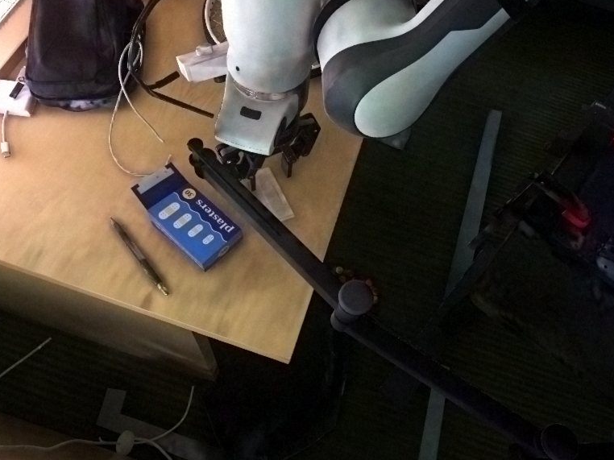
the blue plaster box at (x=203, y=221) z distance from camera (centimetres): 61
measured depth of the spot at (x=261, y=371) (centimetres): 117
which farther the white adaptor at (x=6, y=102) vs the spot at (x=490, y=342): spot at (x=490, y=342)
depth to the pen at (x=145, y=263) (centimetres): 61
the spot at (x=41, y=164) depth from viewpoint (centimetres): 67
the spot at (x=424, y=453) range from camera (centimetres): 127
